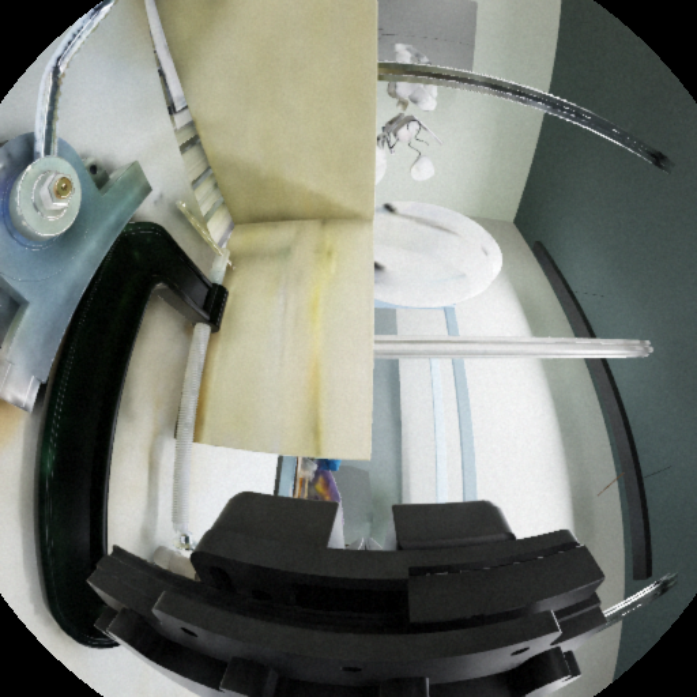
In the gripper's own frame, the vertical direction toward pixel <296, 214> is up.
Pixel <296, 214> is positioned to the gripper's left.
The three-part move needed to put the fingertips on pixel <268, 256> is 10.9 centimeters to the left, 16.0 centimeters up and 19.0 centimeters forward.
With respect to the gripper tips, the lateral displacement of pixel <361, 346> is 0.9 centimeters to the left.
